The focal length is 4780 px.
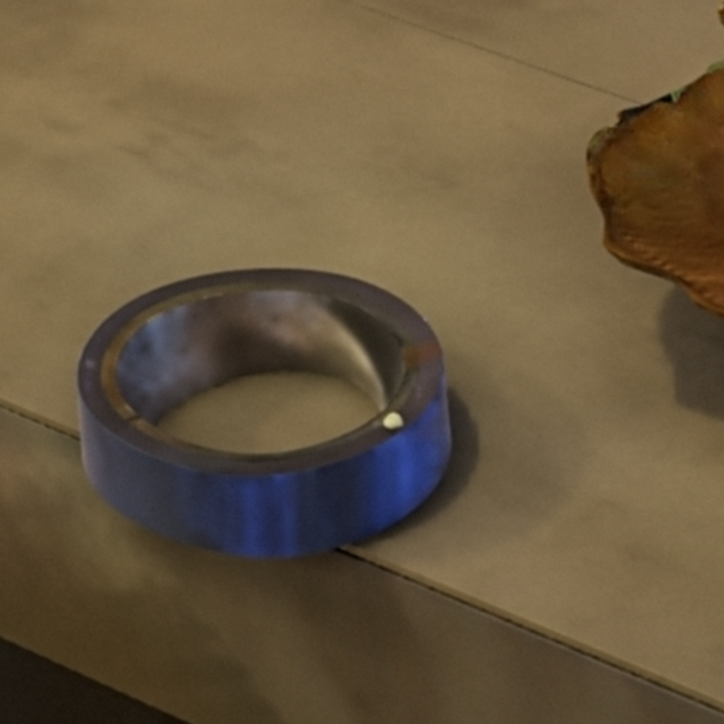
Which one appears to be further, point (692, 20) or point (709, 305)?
point (692, 20)

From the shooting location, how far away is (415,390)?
122.6 centimetres

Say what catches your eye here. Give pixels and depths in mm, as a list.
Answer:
- blue ring (158, 374): 1261 mm

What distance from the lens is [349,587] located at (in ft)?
4.01

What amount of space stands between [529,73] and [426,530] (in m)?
0.23

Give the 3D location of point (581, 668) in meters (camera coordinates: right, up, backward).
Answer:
(0.054, -0.076, -1.182)

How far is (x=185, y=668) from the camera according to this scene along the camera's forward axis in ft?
4.20

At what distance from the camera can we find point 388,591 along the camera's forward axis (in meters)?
1.21

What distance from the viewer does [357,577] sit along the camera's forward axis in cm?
121.7

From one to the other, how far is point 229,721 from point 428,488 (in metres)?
0.10

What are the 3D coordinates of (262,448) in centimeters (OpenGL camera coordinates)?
(-2.6, -2.3, -124.9)

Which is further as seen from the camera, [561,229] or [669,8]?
[669,8]

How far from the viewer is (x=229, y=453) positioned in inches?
47.42

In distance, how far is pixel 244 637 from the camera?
1.26m

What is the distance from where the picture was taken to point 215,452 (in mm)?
1205

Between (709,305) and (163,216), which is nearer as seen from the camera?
(709,305)

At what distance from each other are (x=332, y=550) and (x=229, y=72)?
23.5cm
